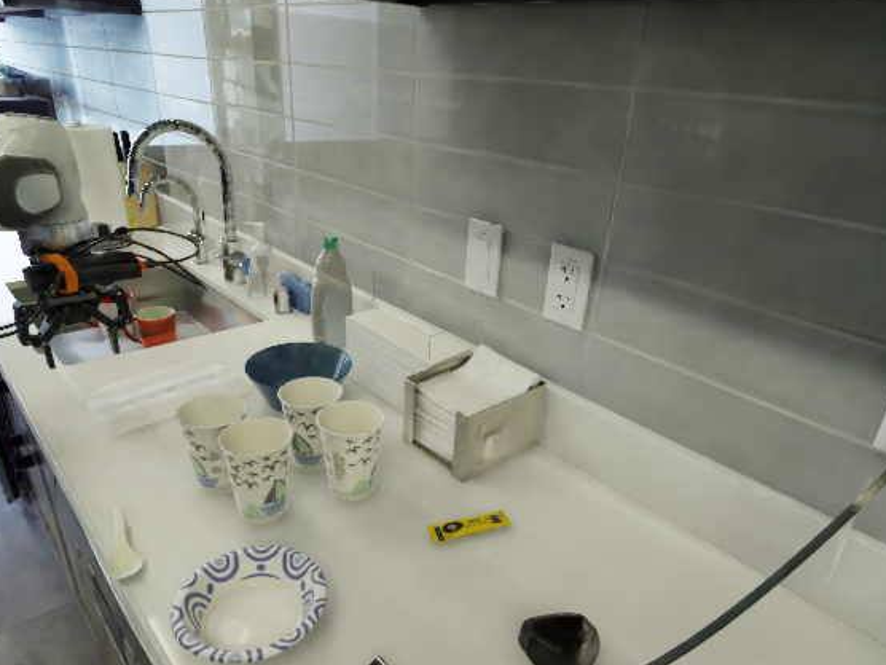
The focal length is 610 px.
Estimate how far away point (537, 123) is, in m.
0.835
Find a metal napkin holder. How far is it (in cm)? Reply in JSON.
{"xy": [477, 439], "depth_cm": 85.5}
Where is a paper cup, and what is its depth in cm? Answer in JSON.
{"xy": [227, 409], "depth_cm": 83.8}
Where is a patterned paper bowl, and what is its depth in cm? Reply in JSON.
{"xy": [243, 606], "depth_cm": 65.5}
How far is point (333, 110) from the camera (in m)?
1.175
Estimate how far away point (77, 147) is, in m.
1.617
